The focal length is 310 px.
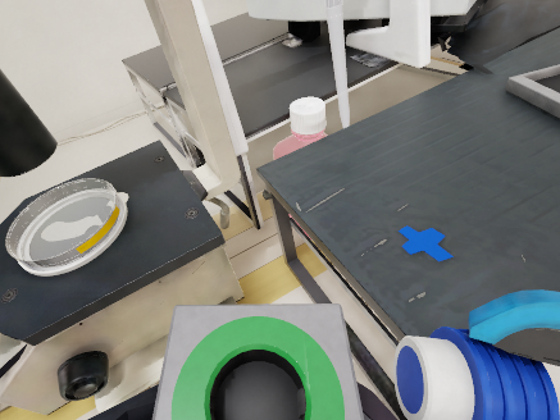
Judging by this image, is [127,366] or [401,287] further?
[127,366]

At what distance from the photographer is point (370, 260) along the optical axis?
0.231 metres

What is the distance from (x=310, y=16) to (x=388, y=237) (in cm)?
41.7

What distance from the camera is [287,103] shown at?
0.414 metres

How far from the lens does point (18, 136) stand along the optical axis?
187 mm

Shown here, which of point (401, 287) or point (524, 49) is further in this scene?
point (524, 49)

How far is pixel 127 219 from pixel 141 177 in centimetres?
5.8

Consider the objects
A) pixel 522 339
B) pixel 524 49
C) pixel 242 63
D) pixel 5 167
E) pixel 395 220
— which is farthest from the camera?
pixel 242 63

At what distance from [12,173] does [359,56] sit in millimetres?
459

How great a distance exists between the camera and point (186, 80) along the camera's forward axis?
22.9 centimetres

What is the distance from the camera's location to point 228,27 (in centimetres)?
72.1

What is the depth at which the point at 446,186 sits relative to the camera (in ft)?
0.903

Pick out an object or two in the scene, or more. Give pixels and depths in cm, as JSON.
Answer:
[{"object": "bottle cap", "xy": [313, 121], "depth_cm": 34.5}, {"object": "blue ribbed cylinder", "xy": [474, 414], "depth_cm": 10.7}, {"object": "white pipette stand", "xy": [411, 4], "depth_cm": 39.2}, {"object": "petri dish", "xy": [37, 241], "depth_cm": 23.3}, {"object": "cube", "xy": [291, 375], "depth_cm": 12.0}]

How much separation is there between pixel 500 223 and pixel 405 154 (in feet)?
0.342

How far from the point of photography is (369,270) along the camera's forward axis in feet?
0.740

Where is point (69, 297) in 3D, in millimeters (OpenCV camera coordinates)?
(-157, 65, 216)

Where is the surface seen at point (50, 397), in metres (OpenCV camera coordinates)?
(-0.248, 0.202, 0.308)

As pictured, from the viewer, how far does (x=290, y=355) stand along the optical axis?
11.3cm
